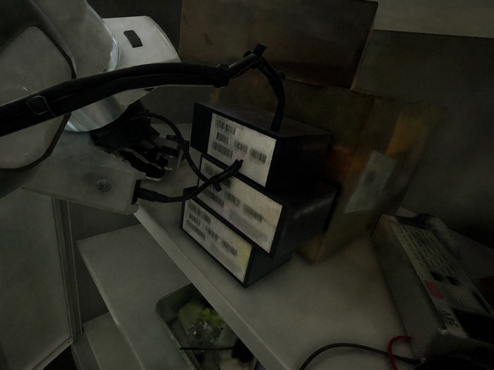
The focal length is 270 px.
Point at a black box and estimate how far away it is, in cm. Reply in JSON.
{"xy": [236, 123], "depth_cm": 22.0}
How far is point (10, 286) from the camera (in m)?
0.563
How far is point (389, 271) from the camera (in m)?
0.298
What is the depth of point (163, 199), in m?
0.227
